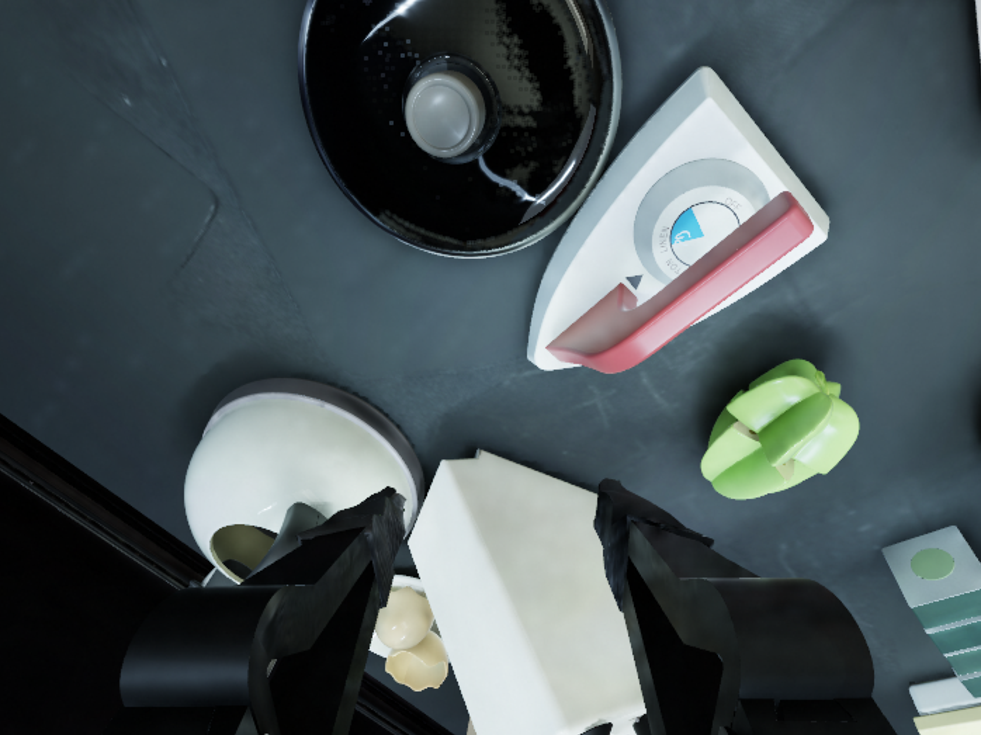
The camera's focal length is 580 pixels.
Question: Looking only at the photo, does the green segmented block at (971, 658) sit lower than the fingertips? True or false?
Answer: True.

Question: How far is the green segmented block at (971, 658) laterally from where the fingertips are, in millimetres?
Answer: It's 243 millimetres to the right.

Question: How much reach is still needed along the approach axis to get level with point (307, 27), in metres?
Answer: Point (307, 27) is 0.103 metres ahead.

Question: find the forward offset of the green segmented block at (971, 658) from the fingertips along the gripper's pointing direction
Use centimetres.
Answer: Estimated 9.1 centimetres.

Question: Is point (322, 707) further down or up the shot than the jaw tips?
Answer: In the shot, point (322, 707) appears further down.

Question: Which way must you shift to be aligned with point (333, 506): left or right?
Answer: I'm going with left.

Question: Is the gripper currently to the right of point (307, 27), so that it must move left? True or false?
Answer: true

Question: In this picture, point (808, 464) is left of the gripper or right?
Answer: Confirmed: right.

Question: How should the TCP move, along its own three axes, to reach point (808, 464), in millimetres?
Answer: You'd move 130 millimetres to the right, 30 millimetres down and 79 millimetres forward.

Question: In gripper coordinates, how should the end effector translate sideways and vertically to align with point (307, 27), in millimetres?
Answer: To line the gripper up with point (307, 27) in its own frame, it should move 70 millimetres to the left and 133 millimetres up.

